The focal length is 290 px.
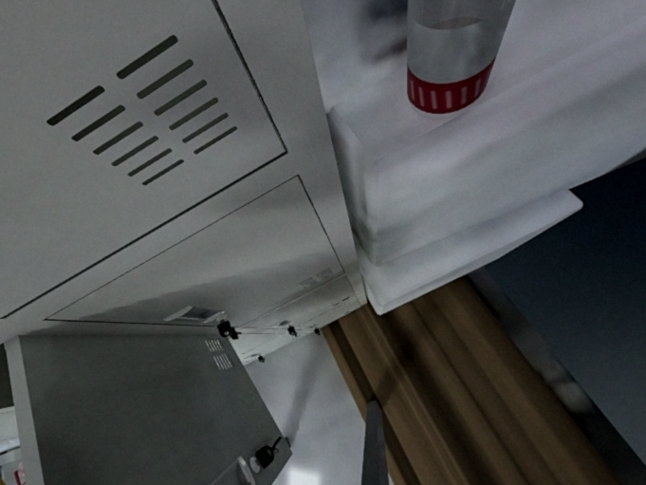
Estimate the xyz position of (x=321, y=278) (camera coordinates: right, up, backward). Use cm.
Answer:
(-2.4, -6.6, -57.5)

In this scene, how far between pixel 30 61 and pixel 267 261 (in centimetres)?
29.3

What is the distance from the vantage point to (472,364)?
124.0cm

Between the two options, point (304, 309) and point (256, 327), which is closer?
point (256, 327)

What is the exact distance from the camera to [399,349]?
4.455 feet

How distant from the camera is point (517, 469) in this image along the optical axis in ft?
3.849

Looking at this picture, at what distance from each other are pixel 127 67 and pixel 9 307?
0.812 feet

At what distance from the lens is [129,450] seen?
0.257 meters

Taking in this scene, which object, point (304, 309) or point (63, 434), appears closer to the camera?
point (63, 434)

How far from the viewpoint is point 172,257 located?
0.773 feet

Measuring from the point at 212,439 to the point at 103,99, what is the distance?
0.424 metres

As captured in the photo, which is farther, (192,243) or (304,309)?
(304,309)

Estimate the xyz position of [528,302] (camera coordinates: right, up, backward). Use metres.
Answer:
(0.681, -0.199, -1.219)

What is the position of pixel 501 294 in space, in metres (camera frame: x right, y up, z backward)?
(0.604, -0.178, -1.235)

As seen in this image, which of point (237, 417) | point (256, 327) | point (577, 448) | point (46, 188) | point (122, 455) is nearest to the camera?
point (46, 188)

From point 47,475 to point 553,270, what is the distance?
1.442 meters

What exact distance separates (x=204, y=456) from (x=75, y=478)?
16.4cm

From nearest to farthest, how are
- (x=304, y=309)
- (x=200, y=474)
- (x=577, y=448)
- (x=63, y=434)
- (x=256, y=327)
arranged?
(x=63, y=434) < (x=200, y=474) < (x=256, y=327) < (x=304, y=309) < (x=577, y=448)

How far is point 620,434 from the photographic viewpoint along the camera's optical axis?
110.2 cm

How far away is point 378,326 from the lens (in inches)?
55.22

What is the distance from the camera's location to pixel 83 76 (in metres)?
0.089

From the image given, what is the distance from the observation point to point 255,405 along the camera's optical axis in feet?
1.754

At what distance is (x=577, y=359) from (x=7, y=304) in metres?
1.451
